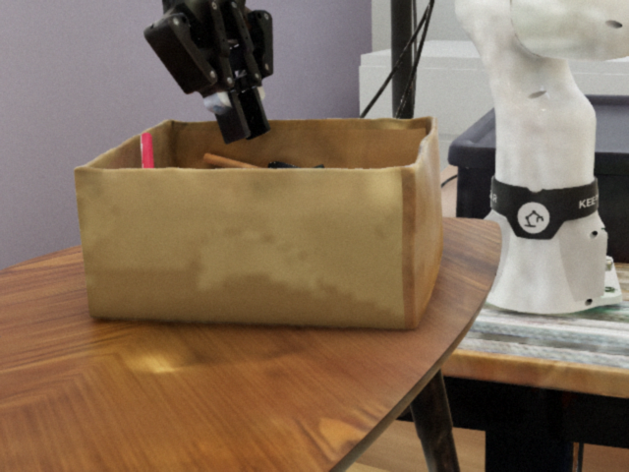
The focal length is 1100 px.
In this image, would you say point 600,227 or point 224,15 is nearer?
point 224,15

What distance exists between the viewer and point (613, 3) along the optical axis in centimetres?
109.1

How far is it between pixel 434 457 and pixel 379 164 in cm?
27.1

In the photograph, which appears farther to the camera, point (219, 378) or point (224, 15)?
point (224, 15)

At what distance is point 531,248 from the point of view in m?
1.230

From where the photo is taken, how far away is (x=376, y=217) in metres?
0.703

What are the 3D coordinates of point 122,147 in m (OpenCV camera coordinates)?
(-0.144, -0.066, 0.826)

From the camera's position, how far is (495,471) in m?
1.303

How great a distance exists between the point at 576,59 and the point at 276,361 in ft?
2.045

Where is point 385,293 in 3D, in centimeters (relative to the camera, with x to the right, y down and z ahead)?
(4.6, 3.7, 71.5)

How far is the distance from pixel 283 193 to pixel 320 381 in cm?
13.3

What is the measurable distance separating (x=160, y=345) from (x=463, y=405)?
651 mm

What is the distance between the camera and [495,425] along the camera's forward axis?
4.197 feet

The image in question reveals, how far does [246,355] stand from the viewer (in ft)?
2.256

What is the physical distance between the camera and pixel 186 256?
735 millimetres

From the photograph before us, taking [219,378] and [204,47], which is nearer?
[219,378]

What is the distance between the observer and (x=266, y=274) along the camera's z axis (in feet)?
2.383
